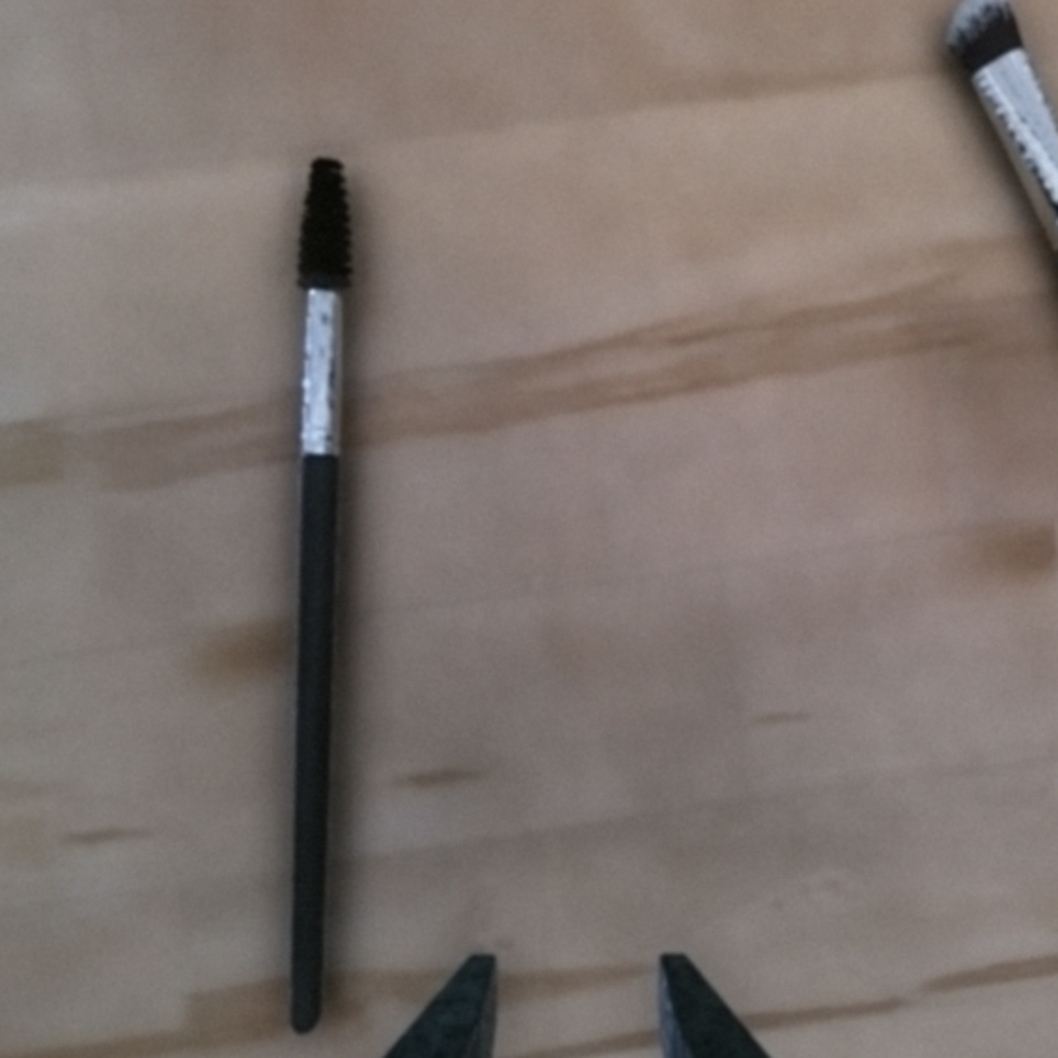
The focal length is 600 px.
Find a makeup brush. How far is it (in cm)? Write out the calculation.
Location: (321, 471)
Endpoints: (316, 1027), (325, 156)
Size in pixels = sqrt((325 - 316)**2 + (1027 - 156)**2) = 871 px
Physical size ~ 15.3 cm
Distance = focal length * physical size / size in pixels = 600 * 15.3 / 871 = 10.5 cm
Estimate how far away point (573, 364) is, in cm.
11.3
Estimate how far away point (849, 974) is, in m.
0.11
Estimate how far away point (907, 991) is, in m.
0.11
